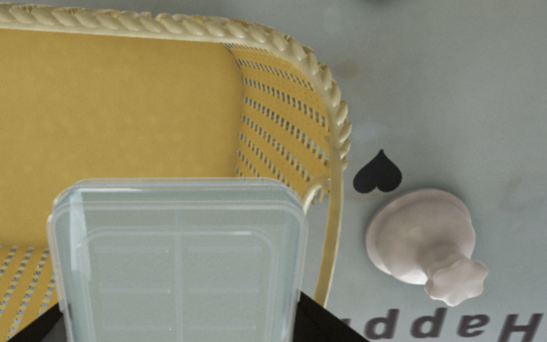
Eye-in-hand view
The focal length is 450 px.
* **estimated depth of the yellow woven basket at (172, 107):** 20.3 centimetres.
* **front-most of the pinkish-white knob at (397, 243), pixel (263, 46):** Pixel (263, 46).
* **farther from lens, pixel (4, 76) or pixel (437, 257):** Pixel (437, 257).
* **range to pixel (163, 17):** 10.5 centimetres.
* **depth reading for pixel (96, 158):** 20.5 centimetres.
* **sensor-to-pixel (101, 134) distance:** 20.1 centimetres.
